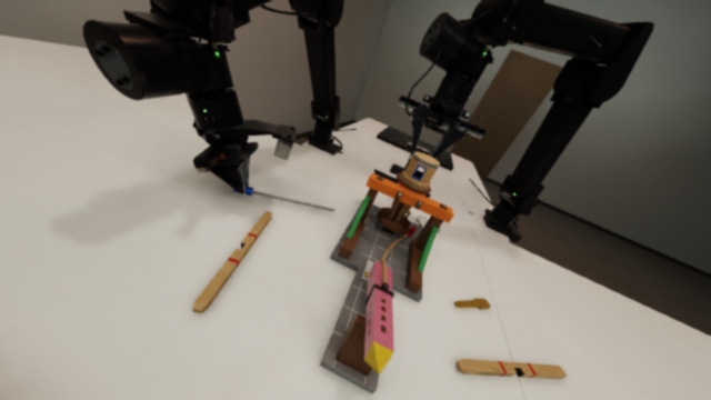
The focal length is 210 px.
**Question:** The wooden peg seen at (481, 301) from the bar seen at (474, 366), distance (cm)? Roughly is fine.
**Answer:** It's about 12 cm.

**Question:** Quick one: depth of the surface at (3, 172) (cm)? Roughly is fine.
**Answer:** It's about 26 cm away.

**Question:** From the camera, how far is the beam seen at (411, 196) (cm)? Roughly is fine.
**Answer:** I'd estimate 32 cm.

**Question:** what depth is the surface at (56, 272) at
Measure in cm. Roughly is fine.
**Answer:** The camera is 20 cm from the surface at (56, 272).

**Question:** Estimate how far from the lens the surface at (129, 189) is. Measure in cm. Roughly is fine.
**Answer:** 30 cm.

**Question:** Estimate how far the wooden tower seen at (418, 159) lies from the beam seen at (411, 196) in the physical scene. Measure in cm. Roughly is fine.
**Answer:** Straight line: 6 cm.

